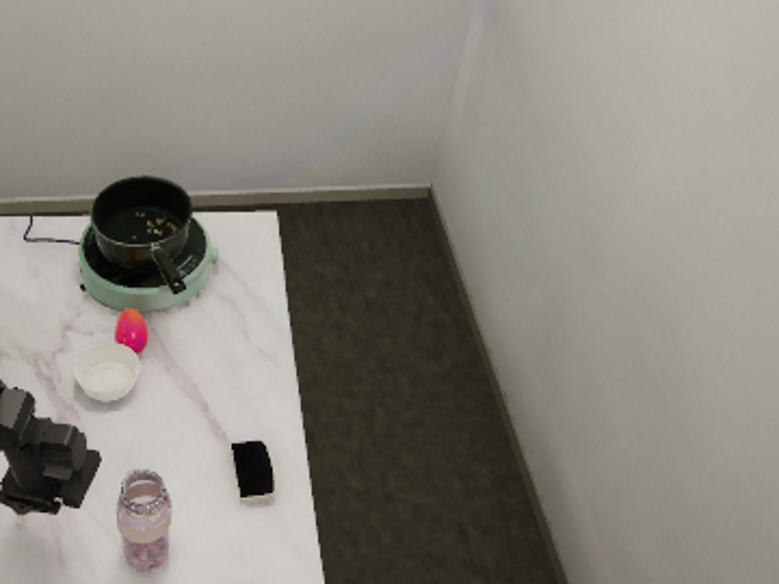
Prompt: To pick up the clear bottle, how wide is it across?
Response: 0.08m.

Prompt: To pick up the white bowl, how wide is it across?
Response: 0.12m.

